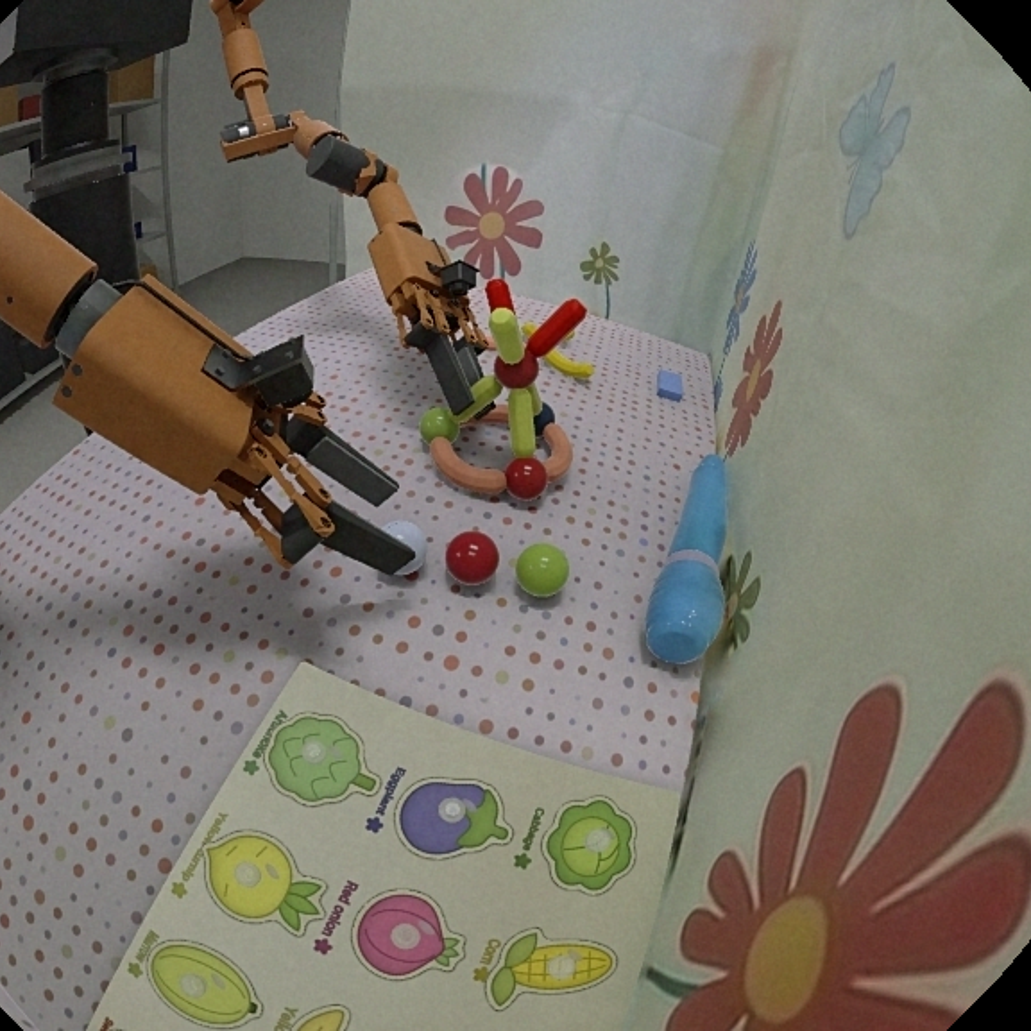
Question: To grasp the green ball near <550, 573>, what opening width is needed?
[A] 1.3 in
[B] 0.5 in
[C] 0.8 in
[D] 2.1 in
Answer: [A]

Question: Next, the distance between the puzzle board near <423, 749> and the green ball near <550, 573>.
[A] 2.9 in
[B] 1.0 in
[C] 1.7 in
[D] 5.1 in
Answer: [D]

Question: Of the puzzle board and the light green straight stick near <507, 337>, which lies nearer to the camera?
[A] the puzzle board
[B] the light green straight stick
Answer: [A]

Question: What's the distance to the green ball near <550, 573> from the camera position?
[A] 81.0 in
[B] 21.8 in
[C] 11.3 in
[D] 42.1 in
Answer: [C]

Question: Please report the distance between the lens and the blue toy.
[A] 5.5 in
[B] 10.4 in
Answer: [B]

